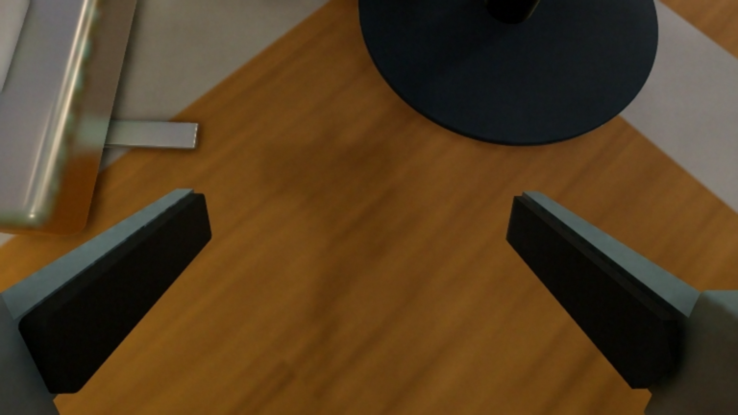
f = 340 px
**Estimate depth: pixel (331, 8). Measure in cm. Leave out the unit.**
54.2

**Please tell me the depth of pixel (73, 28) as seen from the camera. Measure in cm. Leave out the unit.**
42.4

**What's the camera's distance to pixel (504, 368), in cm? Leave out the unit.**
42.1

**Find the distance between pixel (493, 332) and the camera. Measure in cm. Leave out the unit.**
43.1

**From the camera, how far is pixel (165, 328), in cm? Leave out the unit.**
42.4

